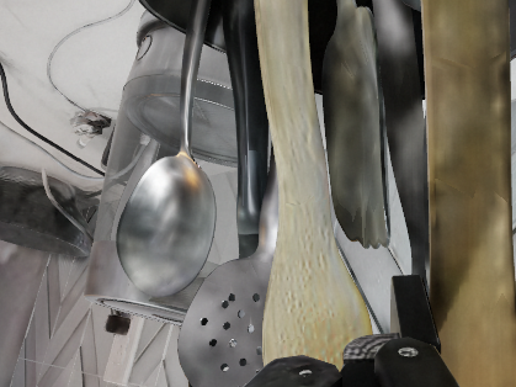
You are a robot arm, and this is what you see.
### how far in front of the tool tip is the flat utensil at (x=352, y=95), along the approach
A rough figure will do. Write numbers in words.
fourteen centimetres

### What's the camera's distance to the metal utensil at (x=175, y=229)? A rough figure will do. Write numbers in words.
thirty-five centimetres

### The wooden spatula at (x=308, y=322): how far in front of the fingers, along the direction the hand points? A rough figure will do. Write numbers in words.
thirteen centimetres

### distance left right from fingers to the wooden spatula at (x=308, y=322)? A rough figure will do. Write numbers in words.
left by five centimetres

